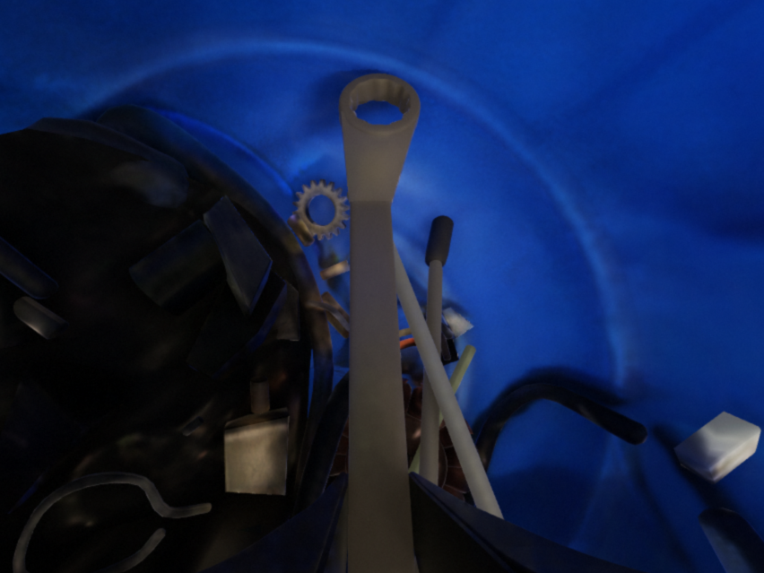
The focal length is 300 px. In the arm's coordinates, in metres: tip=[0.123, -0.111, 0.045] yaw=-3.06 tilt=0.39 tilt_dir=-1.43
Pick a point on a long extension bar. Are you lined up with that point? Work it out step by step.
Long extension bar: pixel (440, 377)
Where the gripper would land: (368, 393)
Error right in the picture ≈ 0.036 m
Error up in the picture ≈ 0.025 m
Picture right, in the arm's axes = (cos(yaw), sin(yaw)) = (cos(-3.06), sin(-3.06)) = (-0.997, -0.082)
Picture up, in the arm's axes = (-sin(yaw), cos(yaw)) = (0.082, -0.997)
Move = error right × picture right + error up × picture up = 0.036 × (-0.997, -0.082) + 0.025 × (0.082, -0.997) = (-0.034, -0.028) m
Goal = tip + move = (0.123, -0.111) + (-0.034, -0.028) = (0.089, -0.139) m
Distance to move = √((-0.034)² + (-0.028)²) = 0.044 m
Lined up (within 0.02 m)? 0.044 ≥ 0.02, so no
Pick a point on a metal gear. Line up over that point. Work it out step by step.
Metal gear: pixel (311, 193)
Where the gripper would land: (368, 393)
Error right in the picture ≈ -0.041 m
Error up in the picture ≈ 0.145 m
Picture right, in the arm's axes = (cos(yaw), sin(yaw)) = (cos(-3.06), sin(-3.06)) = (-0.997, -0.082)
Picture up, in the arm's axes = (-sin(yaw), cos(yaw)) = (0.082, -0.997)
Move = error right × picture right + error up × picture up = -0.041 × (-0.997, -0.082) + 0.145 × (0.082, -0.997) = (0.053, -0.141) m
Goal = tip + move = (0.123, -0.111) + (0.053, -0.141) = (0.176, -0.252) m
Distance to move = √(0.053² + (-0.141)²) = 0.151 m
Lined up already (within 0.02 m)? 0.151 ≥ 0.02, so no
